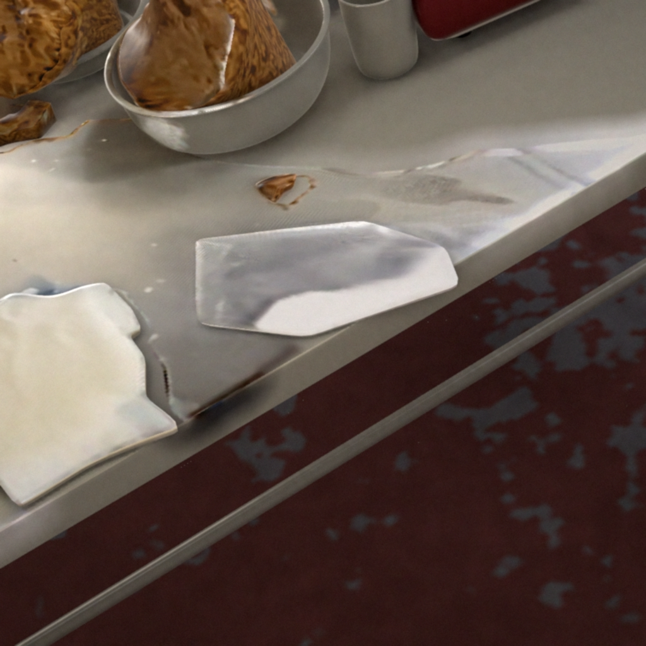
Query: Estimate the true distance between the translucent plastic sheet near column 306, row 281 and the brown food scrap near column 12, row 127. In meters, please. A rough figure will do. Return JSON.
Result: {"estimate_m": 0.5}
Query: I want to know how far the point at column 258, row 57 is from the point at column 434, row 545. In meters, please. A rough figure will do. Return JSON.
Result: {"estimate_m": 0.9}
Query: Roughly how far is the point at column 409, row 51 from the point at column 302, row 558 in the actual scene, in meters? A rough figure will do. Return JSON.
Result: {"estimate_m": 0.9}
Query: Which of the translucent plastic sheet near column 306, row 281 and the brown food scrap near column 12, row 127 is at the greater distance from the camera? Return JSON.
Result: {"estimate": "brown food scrap"}
